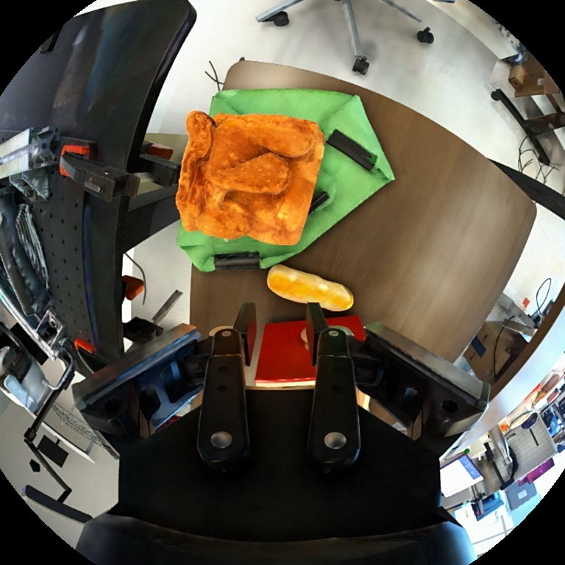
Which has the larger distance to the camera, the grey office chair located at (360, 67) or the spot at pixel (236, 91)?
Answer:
grey office chair located at (360, 67)
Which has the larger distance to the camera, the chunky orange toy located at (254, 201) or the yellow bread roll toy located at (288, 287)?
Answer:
yellow bread roll toy
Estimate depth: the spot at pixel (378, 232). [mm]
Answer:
229
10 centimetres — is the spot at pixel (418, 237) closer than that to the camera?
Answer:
Nope.
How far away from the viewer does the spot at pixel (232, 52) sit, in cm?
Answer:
60
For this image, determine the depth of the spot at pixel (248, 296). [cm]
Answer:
28
